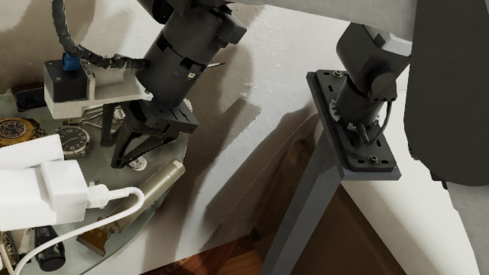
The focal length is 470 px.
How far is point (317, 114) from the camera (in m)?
1.048
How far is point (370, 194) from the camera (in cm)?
90.6
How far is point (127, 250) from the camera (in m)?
1.104
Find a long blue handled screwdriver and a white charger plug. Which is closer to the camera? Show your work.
Long blue handled screwdriver: pixel (26, 100), depth ≈ 57.5 cm
White charger plug: pixel (61, 201), depth ≈ 27.1 cm
Compare the depths: 27.1 < 57.5
Answer: white charger plug
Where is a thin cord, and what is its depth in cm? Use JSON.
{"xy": [80, 231], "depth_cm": 28.6}
